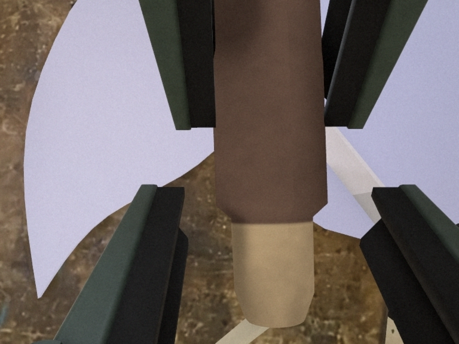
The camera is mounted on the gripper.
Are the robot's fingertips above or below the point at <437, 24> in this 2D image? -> The robot's fingertips appear below the point at <437, 24> in the 2D image.
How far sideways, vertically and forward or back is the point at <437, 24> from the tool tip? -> To get to the point at <437, 24>: 132 mm right, 26 mm up and 184 mm forward.
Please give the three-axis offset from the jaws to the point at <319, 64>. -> 13 mm right, 38 mm up and 19 mm forward to get there.
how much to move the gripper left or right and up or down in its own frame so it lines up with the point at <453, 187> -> Aligning the claw with the point at <453, 187> in the gripper's own frame takes 138 mm right and 69 mm down.
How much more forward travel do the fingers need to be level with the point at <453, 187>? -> Around 119 mm forward.
